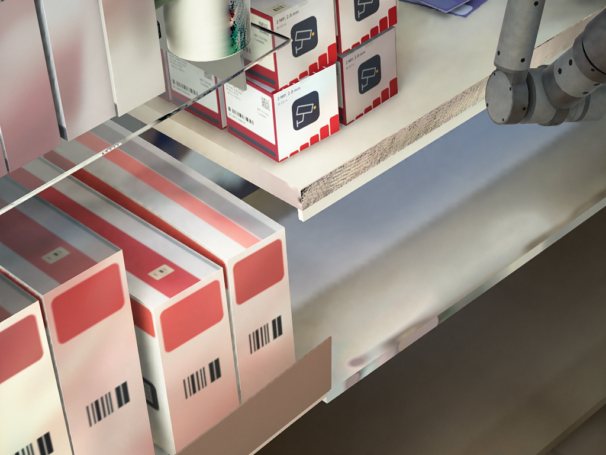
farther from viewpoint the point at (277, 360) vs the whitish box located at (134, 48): point at (277, 360)
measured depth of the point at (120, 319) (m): 1.5
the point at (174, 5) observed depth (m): 1.5
